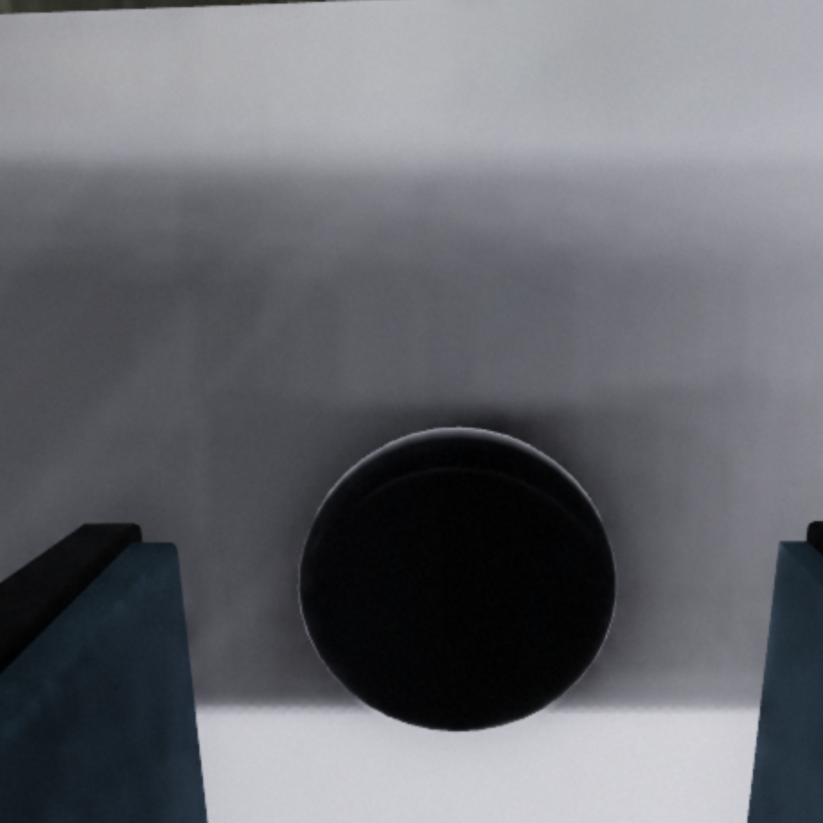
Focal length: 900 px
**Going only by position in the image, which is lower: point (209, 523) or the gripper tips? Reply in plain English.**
In the image, the gripper tips appear lower than point (209, 523).

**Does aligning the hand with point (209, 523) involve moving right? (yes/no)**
No.

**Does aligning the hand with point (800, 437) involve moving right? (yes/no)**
Yes.

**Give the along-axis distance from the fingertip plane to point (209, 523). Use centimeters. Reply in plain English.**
Looking down the gripper's axis, the fingertips are behind point (209, 523) by 3.0 cm.

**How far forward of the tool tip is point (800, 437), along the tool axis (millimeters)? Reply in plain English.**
To be level with point (800, 437), the gripper must still advance 30 mm.

